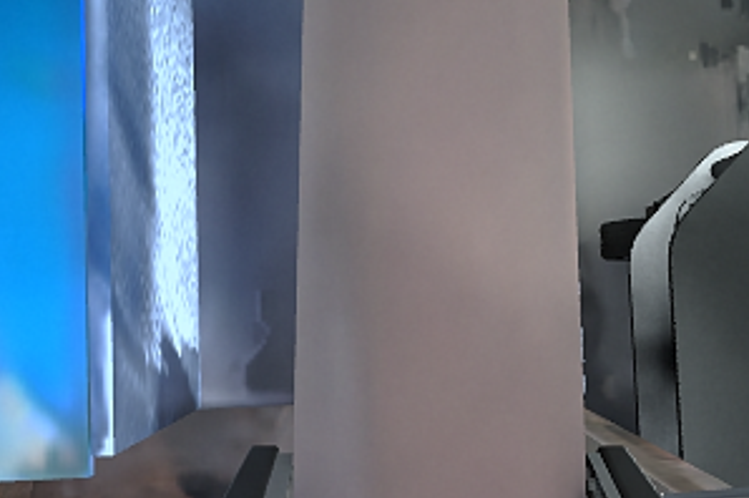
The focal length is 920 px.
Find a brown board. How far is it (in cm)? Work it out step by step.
Position in the image: (431, 86)
Endpoints: (299, 217), (575, 217)
Span in the image = 575 - 299 = 276 px
True span: about 4.5 cm
Distance = focal length * true span / span in the image = 920 * 4.5 / 276 = 15.0 cm
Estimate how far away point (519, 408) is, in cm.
14.3
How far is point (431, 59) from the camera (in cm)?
15.5
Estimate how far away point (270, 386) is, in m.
0.314
